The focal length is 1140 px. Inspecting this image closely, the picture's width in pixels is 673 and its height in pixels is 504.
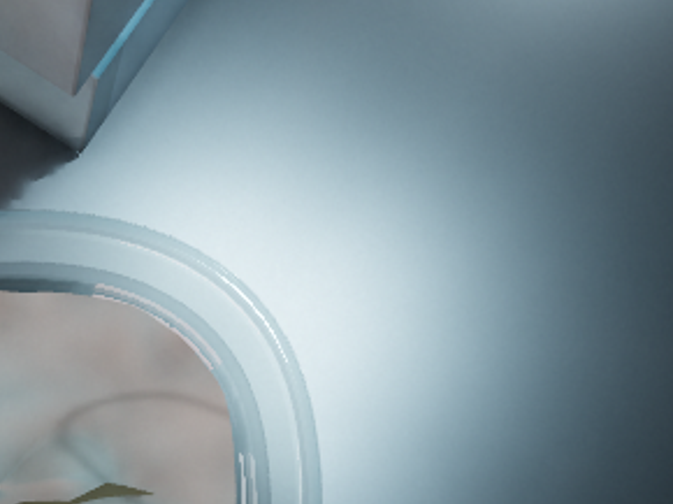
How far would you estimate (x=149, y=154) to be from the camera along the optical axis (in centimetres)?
35.7

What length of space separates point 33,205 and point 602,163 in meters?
0.19

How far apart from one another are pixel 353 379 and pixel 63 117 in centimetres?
12.0

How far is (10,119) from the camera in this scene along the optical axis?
13.65 inches

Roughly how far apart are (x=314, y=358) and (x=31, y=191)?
0.10 metres

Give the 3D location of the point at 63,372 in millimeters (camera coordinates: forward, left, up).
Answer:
(315, 77, -34)

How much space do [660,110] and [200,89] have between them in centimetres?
16.4

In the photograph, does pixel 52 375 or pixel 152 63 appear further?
pixel 152 63

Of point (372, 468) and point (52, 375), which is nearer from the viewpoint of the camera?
point (52, 375)

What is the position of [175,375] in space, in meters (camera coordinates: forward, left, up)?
(0.318, 0.045, -0.035)

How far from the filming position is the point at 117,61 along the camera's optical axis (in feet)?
1.00

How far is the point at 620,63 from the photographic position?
41.4cm

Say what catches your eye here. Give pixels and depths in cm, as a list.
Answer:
- clear glass container (29, 391): 31.3 cm

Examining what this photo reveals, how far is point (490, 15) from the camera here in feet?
1.32

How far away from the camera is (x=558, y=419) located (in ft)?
1.23

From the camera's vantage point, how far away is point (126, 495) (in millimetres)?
316

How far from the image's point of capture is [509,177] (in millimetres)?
391
